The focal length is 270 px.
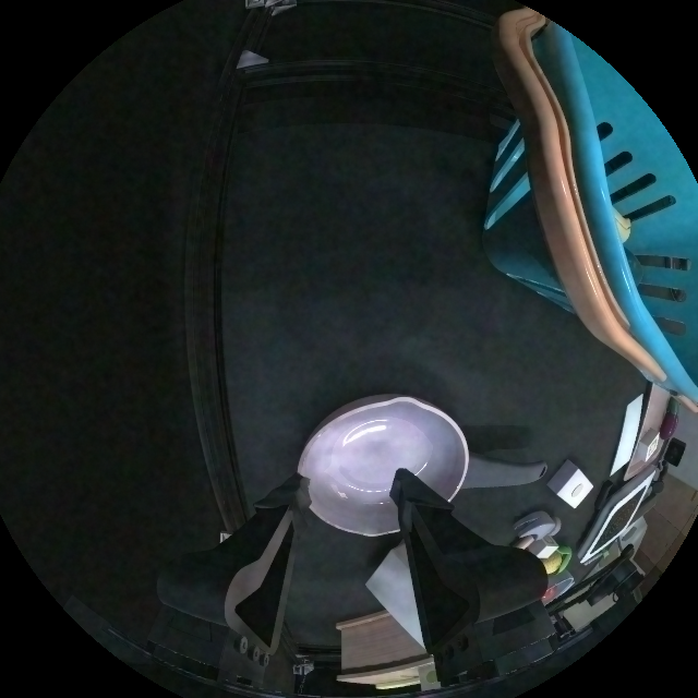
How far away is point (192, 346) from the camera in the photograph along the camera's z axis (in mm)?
156

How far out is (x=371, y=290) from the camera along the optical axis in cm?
17.0

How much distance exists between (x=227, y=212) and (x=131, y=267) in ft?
0.274

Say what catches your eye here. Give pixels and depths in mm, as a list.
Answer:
- hammer (546, 524): 190 mm
- white block (568, 480): 185 mm
- white induction cooker (609, 502): 206 mm
- flat white slab (627, 446): 203 mm

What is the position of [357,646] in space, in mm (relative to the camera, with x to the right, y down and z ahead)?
(12, 420, 205)

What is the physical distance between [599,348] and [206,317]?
342mm

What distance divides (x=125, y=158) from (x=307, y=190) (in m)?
0.117

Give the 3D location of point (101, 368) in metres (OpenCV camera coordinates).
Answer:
(-0.113, 0.009, 0.084)

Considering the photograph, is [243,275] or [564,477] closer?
[243,275]

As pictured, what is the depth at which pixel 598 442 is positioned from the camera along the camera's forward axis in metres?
0.204

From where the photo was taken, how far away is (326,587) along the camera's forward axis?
0.761ft

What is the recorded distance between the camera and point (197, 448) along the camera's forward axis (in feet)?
0.589

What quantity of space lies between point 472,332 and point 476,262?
0.050 m

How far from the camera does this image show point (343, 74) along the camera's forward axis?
0.125 m

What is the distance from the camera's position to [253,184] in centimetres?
15.4

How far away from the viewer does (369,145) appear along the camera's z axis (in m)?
0.150

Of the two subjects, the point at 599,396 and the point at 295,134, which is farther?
the point at 599,396
